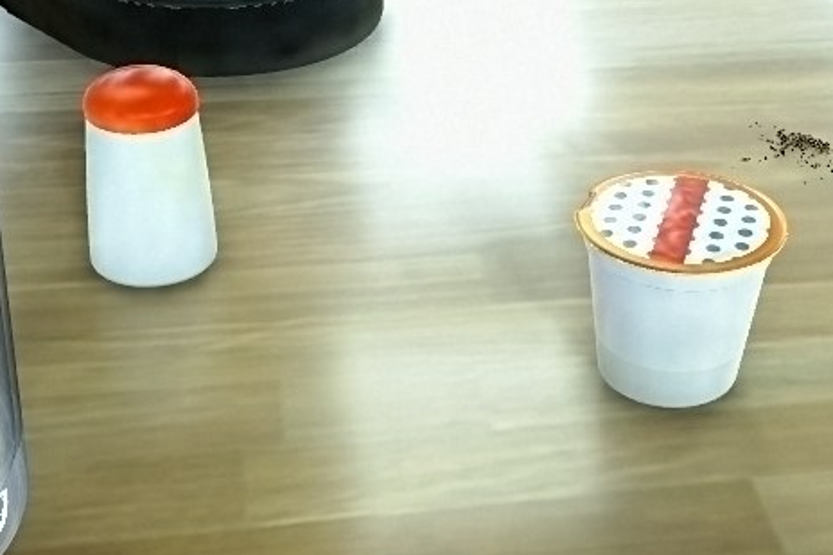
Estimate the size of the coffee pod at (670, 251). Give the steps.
Physical size ≈ 5.9 cm
Opposite edges: (620, 393), (700, 170)
Size in pixels = sqrt((700 - 620)^2 + (393 - 170)^2) = 237 px
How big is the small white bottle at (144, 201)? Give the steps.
Physical size ≈ 3.2 cm
Opposite edges: (88, 206), (211, 197)
Size in pixels = sqrt((211 - 88)^2 + (206 - 197)^2) = 123 px
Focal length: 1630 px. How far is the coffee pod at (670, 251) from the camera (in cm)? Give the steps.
Depth = focal length * physical size / size in pixels = 1630 * 5.9 / 237 = 40.6 cm
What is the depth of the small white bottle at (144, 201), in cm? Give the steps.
Depth = focal length * physical size / size in pixels = 1630 * 3.2 / 123 = 42.4 cm
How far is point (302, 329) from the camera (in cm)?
42.2
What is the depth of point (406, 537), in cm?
35.3
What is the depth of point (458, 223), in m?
0.473
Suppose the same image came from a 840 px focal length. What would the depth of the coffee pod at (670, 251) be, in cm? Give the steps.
Depth = focal length * physical size / size in pixels = 840 * 5.9 / 237 = 20.9 cm
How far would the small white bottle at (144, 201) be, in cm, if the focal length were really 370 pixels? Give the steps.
Depth = focal length * physical size / size in pixels = 370 * 3.2 / 123 = 9.6 cm
